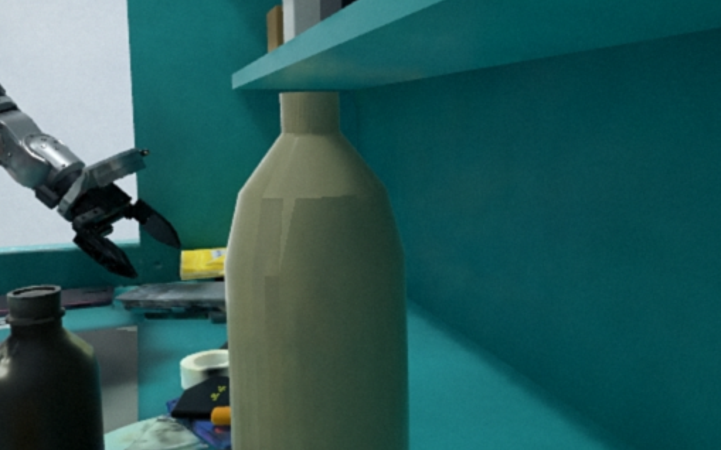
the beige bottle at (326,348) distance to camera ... 31.6 centimeters
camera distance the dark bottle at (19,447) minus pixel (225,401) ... -16.9 centimeters
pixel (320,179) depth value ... 31.9 centimeters
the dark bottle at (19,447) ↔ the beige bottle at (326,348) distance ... 16.2 centimeters
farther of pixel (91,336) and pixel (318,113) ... Pixel (91,336)
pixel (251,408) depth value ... 33.2 centimeters
